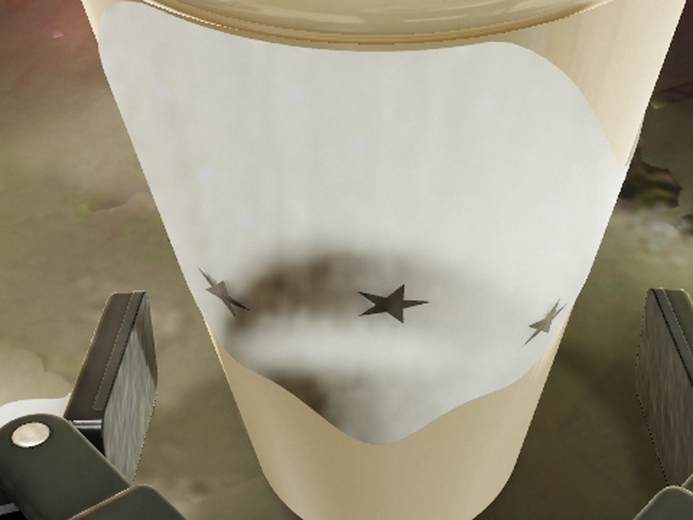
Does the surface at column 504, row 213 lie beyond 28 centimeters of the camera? Nope
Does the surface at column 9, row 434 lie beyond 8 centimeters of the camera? Yep
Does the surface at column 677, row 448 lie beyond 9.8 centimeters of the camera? Yep
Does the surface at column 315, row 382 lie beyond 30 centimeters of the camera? Nope
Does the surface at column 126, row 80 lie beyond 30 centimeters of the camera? Nope
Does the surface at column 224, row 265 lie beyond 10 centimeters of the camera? Yep
